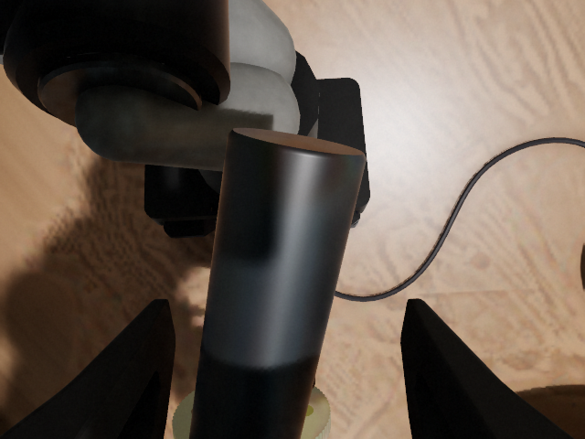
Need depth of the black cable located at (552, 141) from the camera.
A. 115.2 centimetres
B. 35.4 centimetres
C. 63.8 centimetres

B. 35.4 centimetres

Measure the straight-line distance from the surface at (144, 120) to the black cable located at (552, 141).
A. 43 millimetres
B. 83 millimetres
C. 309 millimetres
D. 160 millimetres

C. 309 millimetres

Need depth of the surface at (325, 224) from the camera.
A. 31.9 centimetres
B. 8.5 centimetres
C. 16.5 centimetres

B. 8.5 centimetres

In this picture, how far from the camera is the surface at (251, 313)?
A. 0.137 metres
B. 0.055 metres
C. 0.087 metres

C. 0.087 metres

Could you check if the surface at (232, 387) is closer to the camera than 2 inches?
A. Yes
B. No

B. No

